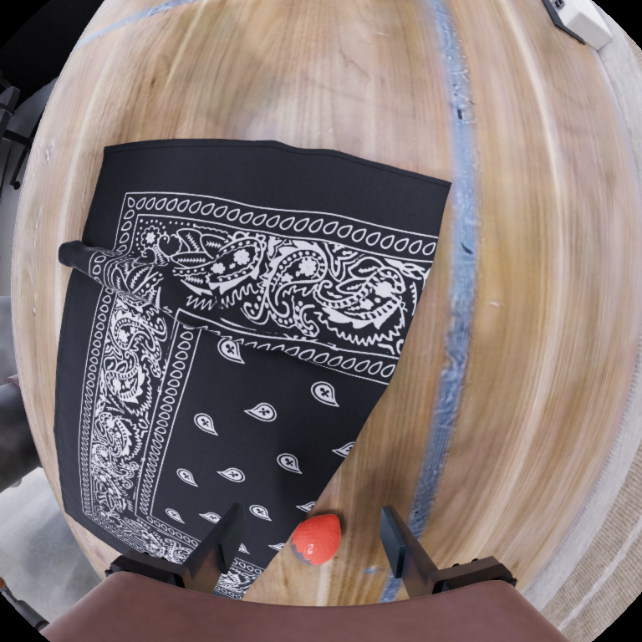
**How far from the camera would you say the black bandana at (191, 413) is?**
Looks like 20.1 cm.

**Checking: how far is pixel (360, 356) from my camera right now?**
18.8 cm or so.

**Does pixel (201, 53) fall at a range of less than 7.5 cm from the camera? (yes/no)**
No

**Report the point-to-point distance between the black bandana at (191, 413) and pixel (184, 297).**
I get 9.2 cm.

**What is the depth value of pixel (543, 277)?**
Approximately 18.1 cm.

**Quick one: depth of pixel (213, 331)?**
19.0 cm.

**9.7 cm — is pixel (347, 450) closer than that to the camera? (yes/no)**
No

